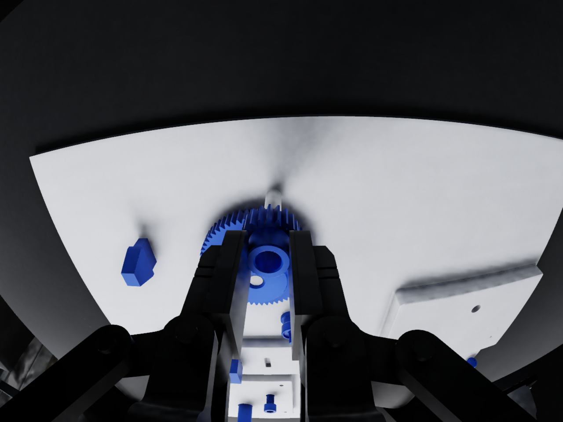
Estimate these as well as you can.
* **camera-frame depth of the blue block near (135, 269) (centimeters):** 12.7
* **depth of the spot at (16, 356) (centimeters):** 58.2
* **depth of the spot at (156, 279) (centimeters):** 16.4
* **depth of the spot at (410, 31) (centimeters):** 9.7
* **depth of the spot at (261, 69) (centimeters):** 10.8
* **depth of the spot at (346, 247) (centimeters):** 14.9
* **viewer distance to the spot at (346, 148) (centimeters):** 12.0
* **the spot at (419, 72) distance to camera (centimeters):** 10.6
